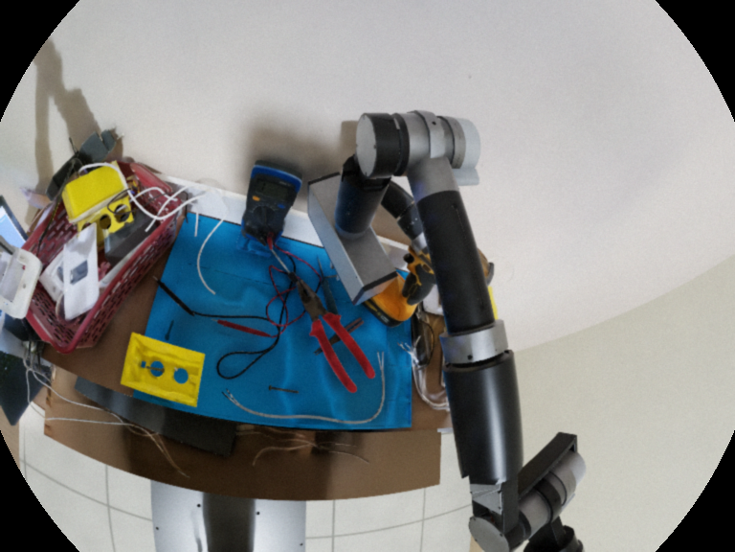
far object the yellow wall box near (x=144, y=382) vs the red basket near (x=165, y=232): the red basket
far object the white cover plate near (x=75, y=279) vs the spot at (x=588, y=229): the spot at (x=588, y=229)
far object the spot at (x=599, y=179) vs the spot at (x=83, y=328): the spot at (x=599, y=179)
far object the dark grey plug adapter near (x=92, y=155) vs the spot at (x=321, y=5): the dark grey plug adapter near (x=92, y=155)
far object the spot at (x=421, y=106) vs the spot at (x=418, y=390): the spot at (x=418, y=390)
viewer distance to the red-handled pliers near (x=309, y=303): 41.3 cm
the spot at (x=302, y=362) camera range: 39.7 cm
